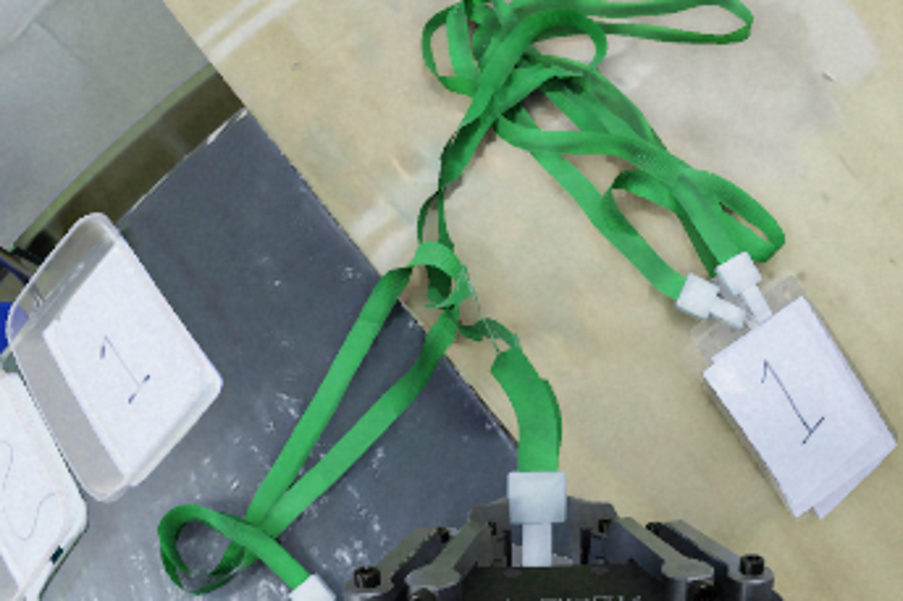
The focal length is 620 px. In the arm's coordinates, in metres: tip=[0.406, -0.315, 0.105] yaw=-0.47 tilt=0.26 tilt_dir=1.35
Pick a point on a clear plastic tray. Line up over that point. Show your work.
Clear plastic tray: pixel (9, 523)
Where the gripper would land: (539, 491)
Gap right in the image ≈ -0.389 m
Gap up in the image ≈ -0.037 m
Image right, in the arm's axes = (cos(yaw), sin(yaw)) = (cos(-0.47), sin(-0.47)) = (0.892, -0.453)
Image up, in the arm's axes = (-sin(yaw), cos(yaw)) = (0.453, 0.892)
Move = gap right × image right + gap up × image up = -0.389 × (0.892, -0.453) + (-0.037) × (0.453, 0.892) = (-0.364, 0.143) m
New position = tip + move = (0.406, -0.315) + (-0.364, 0.143) = (0.042, -0.172) m
Length of the move = √((-0.364)² + 0.143²) = 0.391 m
Lined up before moving (within 0.02 m)? 0.391 ≥ 0.02, so no
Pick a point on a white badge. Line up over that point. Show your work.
White badge: pixel (775, 384)
Where the gripper would land: (539, 491)
Gap right in the image ≈ 0.132 m
Gap up in the image ≈ 0.055 m
Image right, in the arm's axes = (cos(yaw), sin(yaw)) = (cos(-0.47), sin(-0.47)) = (0.892, -0.453)
Image up, in the arm's axes = (-sin(yaw), cos(yaw)) = (0.453, 0.892)
Move = gap right × image right + gap up × image up = 0.132 × (0.892, -0.453) + 0.055 × (0.453, 0.892) = (0.143, -0.011) m
New position = tip + move = (0.406, -0.315) + (0.143, -0.011) = (0.549, -0.326) m
Length of the move = √(0.143² + (-0.011)²) = 0.143 m
Lined up before moving (within 0.02 m)? 0.143 ≥ 0.02, so no
